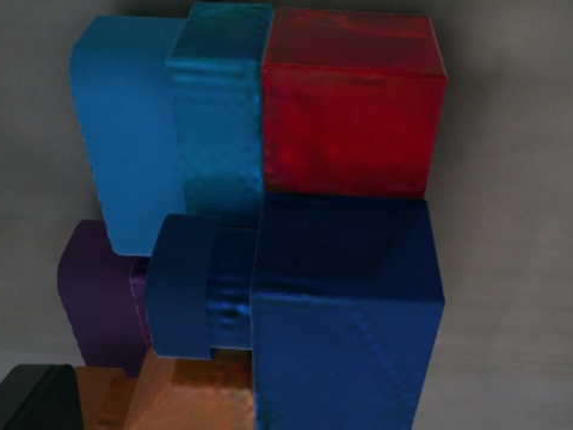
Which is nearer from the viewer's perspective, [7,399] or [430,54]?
[7,399]

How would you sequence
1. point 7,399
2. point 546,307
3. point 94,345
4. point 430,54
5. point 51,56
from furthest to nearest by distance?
1. point 546,307
2. point 94,345
3. point 51,56
4. point 430,54
5. point 7,399

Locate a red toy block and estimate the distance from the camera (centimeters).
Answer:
(322, 79), 11.8 centimeters

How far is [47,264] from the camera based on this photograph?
0.673ft

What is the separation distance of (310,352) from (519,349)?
0.128m

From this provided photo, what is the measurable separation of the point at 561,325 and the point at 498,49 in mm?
113

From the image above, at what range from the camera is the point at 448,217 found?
0.180 m

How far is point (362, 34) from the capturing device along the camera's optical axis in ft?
0.425

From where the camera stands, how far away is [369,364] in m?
0.125

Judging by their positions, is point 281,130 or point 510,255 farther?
point 510,255

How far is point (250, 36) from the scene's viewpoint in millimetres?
126

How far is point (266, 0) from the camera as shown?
140 mm

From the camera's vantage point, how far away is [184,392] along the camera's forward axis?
136 mm

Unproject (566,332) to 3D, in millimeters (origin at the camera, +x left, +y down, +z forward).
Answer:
(-101, 43, 211)

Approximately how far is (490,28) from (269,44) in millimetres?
56

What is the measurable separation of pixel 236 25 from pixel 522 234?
4.33 inches

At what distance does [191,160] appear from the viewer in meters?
0.133

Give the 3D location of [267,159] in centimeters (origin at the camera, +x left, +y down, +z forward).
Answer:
(0.4, -1.2, 13.1)

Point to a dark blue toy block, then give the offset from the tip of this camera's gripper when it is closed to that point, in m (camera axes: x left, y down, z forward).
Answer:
(300, 303), offset (0.005, -0.012, 0.021)
